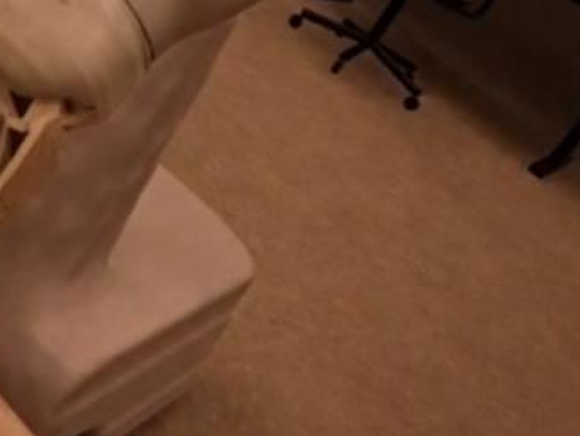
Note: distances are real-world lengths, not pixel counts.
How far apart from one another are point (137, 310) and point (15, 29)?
0.603 m

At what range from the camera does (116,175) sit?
0.857 meters

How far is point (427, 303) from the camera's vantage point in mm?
2178

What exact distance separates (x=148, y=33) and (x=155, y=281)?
0.634 meters

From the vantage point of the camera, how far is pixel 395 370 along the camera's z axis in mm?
1836

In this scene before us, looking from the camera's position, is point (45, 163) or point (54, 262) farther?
point (54, 262)

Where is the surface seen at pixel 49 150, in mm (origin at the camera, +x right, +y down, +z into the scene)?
(-127, -35, 443)

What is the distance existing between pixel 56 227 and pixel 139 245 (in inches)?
9.63

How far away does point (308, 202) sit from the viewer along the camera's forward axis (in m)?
2.258

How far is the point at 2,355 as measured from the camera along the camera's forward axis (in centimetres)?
87.9

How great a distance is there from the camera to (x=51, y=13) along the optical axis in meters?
0.434

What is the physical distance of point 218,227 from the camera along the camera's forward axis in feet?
4.138

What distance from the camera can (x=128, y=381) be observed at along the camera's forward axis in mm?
1011

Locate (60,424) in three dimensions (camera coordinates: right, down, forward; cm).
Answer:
(-24.1, 21.6, 90.0)

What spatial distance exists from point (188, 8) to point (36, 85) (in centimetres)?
9.7

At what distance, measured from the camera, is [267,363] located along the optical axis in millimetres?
1594

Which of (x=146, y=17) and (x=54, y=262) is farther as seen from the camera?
(x=54, y=262)

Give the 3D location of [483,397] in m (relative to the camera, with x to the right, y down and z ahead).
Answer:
(0.410, 0.382, 1.960)

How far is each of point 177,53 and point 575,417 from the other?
5.442 ft

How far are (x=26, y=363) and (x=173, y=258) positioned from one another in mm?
293
